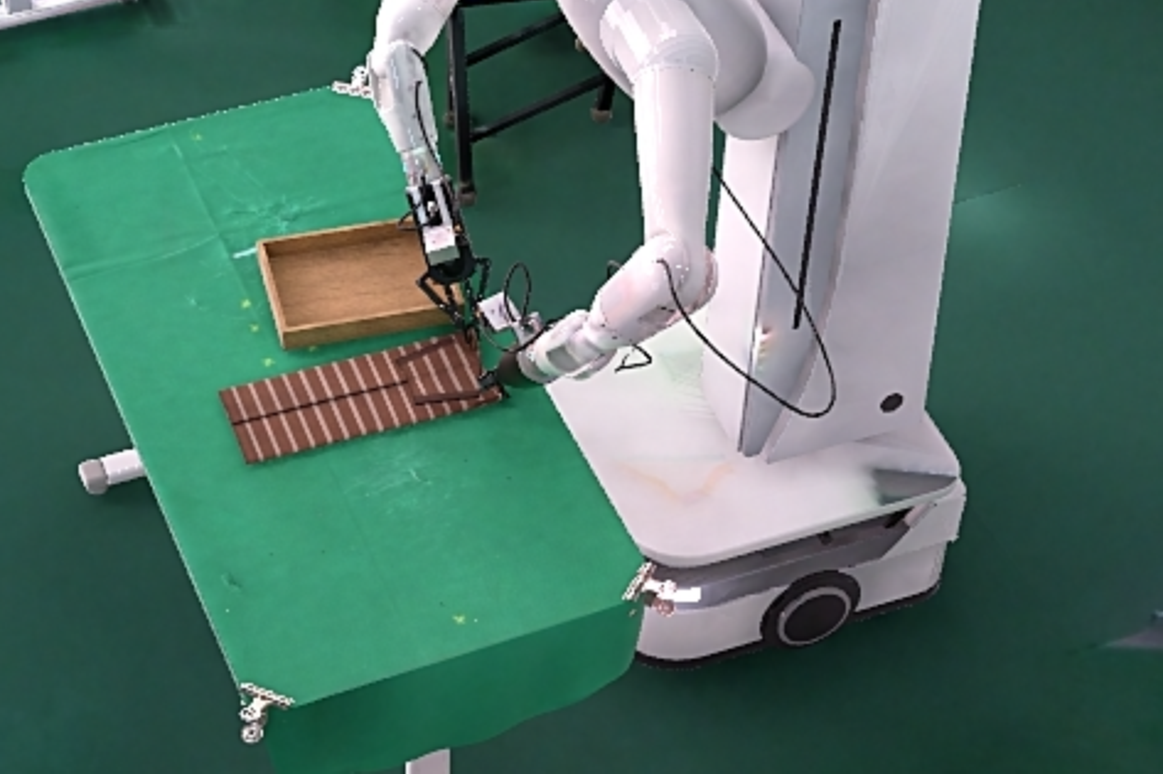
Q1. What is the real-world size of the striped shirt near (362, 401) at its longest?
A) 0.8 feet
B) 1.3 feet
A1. B) 1.3 feet

